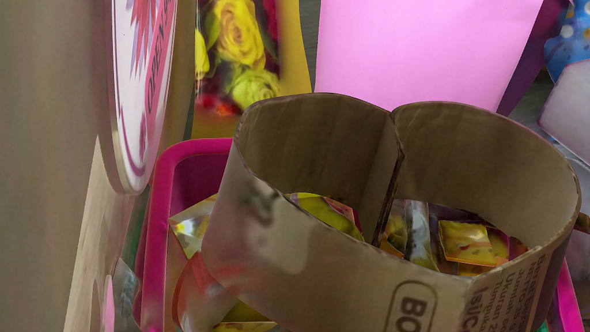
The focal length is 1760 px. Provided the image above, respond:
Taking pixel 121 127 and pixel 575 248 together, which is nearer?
pixel 121 127

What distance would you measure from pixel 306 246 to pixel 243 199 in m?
0.043

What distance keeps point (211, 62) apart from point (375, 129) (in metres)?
0.181

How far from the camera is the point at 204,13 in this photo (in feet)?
3.561

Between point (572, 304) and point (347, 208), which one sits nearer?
point (572, 304)

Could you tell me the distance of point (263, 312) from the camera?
0.856 metres

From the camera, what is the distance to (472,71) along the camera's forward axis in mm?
1059

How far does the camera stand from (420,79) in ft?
3.448

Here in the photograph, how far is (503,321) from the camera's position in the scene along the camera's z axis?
84.6cm

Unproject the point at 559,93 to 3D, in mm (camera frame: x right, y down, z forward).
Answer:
(162, -45, 1074)

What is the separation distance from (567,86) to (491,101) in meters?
0.047

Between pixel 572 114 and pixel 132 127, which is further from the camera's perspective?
pixel 572 114

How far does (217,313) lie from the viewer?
0.934 meters

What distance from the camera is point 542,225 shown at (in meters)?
0.950

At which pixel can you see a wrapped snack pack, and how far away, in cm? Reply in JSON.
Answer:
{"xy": [460, 242], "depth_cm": 96.2}

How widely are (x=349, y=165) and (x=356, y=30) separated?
0.397 ft

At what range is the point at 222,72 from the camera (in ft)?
3.584

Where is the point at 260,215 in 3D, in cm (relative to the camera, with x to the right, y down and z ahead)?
(-1.7, 2.4, 84.3)

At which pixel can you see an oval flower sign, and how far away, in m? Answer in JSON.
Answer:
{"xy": [146, 76], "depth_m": 0.904}
